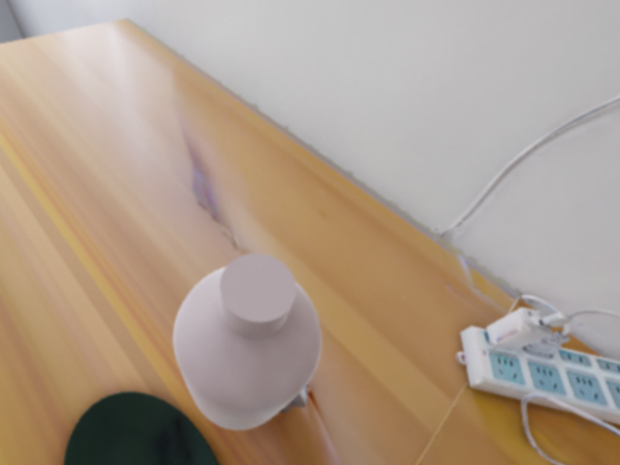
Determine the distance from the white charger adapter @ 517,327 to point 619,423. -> 16.9 cm
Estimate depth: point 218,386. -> 14.8 cm
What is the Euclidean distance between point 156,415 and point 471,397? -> 33.7 cm
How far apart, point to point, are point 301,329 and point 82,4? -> 132.2 cm
